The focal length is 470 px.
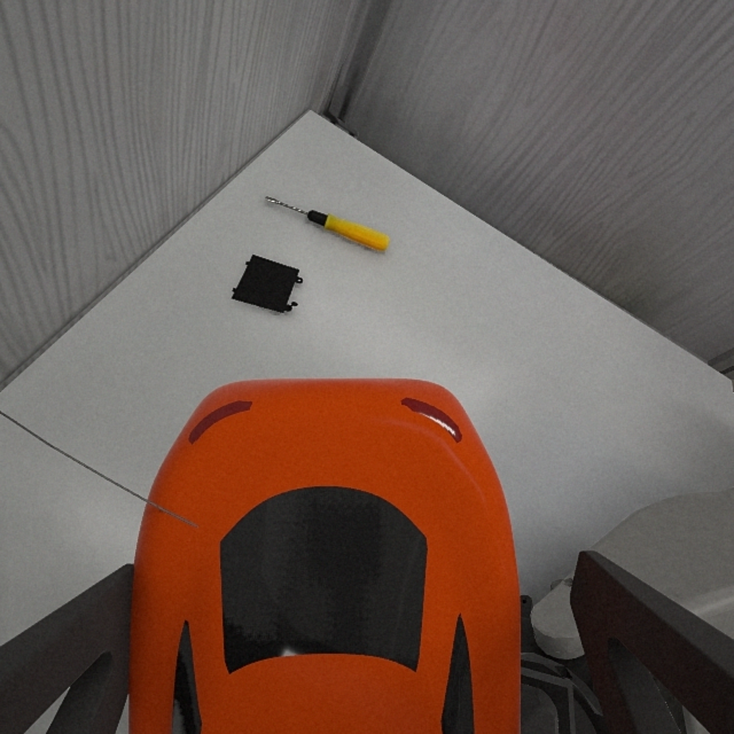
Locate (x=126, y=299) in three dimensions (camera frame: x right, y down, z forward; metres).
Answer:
(-0.193, -0.054, 0.377)

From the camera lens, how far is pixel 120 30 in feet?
0.847

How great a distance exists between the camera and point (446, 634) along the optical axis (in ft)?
0.277

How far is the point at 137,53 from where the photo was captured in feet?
0.914

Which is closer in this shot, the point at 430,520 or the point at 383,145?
the point at 430,520

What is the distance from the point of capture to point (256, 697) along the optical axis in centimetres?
8.0

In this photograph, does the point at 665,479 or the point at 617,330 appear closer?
the point at 665,479

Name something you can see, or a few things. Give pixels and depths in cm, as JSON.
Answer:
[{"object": "black battery cover", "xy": [278, 278], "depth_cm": 44.1}, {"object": "yellow screwdriver", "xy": [354, 235], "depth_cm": 49.9}]

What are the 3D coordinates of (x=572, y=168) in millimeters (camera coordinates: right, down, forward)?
(266, -257, 606)

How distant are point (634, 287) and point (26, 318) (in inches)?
28.74

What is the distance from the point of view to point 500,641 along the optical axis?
0.289ft

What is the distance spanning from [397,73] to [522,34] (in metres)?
0.156

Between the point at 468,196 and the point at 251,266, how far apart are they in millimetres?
389

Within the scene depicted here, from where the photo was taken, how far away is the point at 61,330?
34.9 cm

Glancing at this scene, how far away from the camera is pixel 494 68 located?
56.0 centimetres

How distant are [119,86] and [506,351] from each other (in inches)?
16.25

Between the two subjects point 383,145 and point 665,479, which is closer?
point 665,479

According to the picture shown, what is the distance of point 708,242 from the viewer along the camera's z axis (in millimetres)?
609
